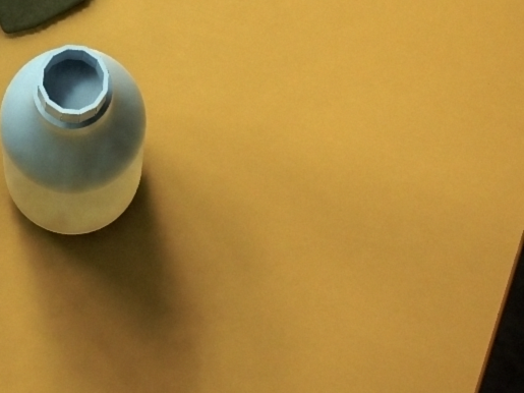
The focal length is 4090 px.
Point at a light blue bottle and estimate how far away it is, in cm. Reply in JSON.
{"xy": [75, 188], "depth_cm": 192.5}
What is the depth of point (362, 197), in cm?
208.4
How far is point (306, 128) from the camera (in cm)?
209.1
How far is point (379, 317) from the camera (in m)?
2.073
